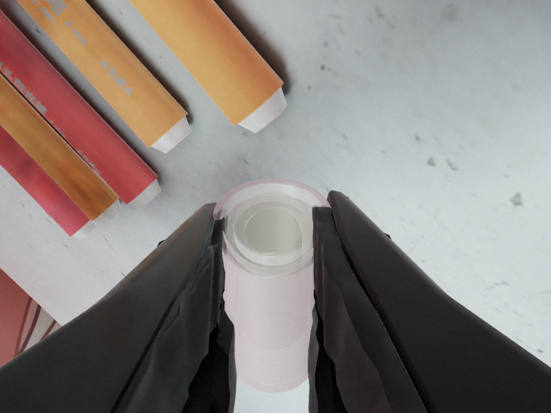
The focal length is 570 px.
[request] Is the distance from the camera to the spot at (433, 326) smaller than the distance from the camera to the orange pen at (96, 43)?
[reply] yes
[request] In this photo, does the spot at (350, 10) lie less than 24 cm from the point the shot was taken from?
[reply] yes
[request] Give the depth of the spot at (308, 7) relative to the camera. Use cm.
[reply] 12.3
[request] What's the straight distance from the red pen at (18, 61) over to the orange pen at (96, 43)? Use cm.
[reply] 5.3
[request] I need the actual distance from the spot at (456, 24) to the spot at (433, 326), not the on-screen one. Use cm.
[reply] 8.0
